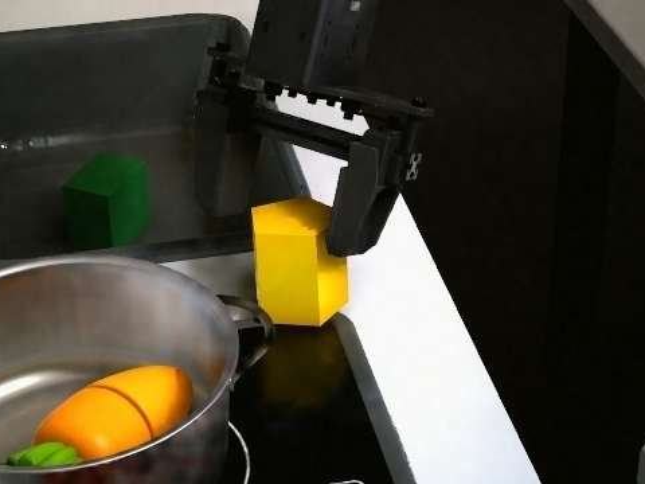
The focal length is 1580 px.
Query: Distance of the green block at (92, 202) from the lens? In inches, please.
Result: About 30.7 in
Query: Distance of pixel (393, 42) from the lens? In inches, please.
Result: About 84.2 in
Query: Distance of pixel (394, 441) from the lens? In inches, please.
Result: About 22.7 in
